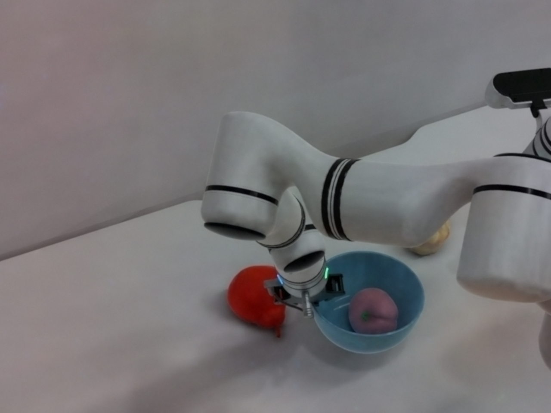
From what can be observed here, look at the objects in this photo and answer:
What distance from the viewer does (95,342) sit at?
68.06 inches

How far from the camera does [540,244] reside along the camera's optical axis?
100.4 centimetres

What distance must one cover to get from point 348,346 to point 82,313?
37.4cm

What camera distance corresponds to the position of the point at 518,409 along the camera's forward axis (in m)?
1.68

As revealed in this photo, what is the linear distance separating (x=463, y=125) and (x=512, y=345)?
0.47m

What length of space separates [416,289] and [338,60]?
390 mm

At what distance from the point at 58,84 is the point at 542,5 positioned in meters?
0.81

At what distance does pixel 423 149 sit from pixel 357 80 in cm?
17.8

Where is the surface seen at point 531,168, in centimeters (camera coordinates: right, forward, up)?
(20.0, 101.5, 3.0)

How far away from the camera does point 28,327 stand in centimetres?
174.3

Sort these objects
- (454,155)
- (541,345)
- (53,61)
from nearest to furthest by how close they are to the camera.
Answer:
(541,345) → (53,61) → (454,155)

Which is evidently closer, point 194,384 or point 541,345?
point 541,345

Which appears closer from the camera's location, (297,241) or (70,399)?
(297,241)

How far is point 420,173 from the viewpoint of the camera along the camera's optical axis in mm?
1064

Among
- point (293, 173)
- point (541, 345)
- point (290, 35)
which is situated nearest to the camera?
point (293, 173)

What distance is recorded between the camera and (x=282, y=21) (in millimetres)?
1801

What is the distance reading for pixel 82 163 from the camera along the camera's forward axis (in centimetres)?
178.8

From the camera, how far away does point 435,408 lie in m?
1.67

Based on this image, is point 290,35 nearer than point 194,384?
No

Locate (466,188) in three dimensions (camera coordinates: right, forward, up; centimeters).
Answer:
(15.6, 106.0, 1.5)

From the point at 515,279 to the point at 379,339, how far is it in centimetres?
64.5

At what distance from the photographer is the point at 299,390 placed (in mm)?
1684

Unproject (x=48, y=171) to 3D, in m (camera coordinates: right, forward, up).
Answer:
(-0.308, 1.767, 0.048)
